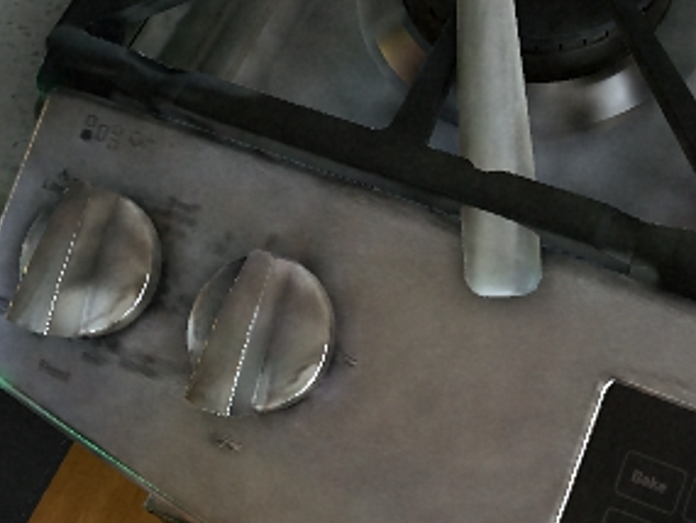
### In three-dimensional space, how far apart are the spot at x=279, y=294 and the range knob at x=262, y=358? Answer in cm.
2.1 centimetres

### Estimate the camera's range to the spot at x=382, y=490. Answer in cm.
34.4 centimetres

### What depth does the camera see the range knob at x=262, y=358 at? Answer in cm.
34.3 centimetres

